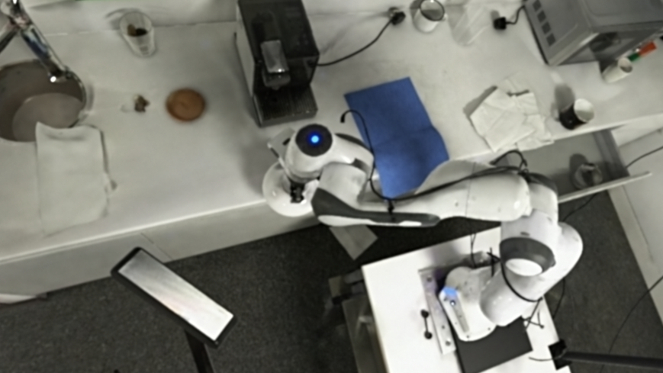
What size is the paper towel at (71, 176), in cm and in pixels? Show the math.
Actual span ≈ 25.2 cm
Edge pixels: (67, 128), (75, 224)
Span in the image = √((75 - 67)² + (224 - 128)²) = 96 px
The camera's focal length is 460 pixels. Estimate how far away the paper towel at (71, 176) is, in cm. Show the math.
Distance from the camera = focal length × actual span / span in the image = 460 × 25.2 / 96 = 120.8 cm
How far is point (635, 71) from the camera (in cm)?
192.6
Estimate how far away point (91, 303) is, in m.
1.81
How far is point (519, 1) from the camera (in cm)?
184.5
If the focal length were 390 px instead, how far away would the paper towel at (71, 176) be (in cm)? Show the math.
Distance from the camera = focal length × actual span / span in the image = 390 × 25.2 / 96 = 102.4 cm
